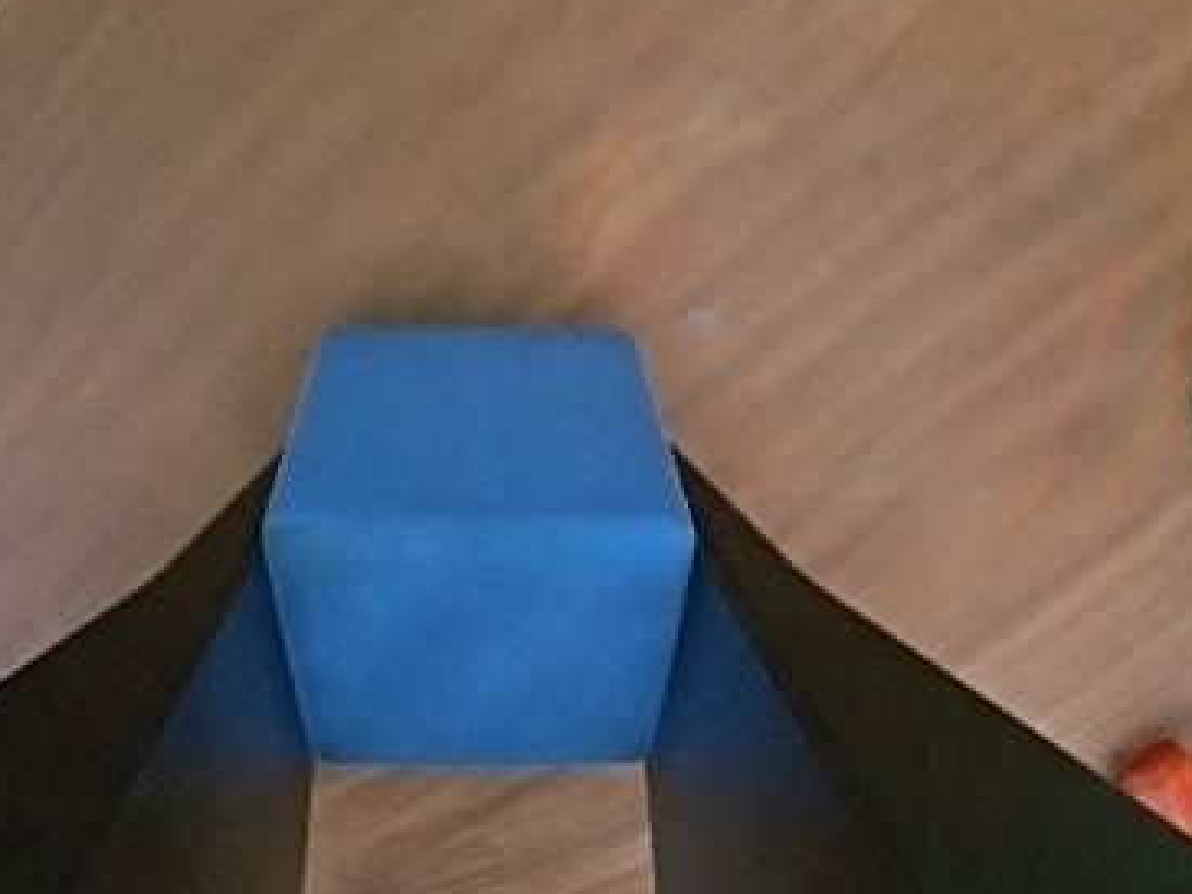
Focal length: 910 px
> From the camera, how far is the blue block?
~6.1cm
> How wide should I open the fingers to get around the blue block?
~3.0cm
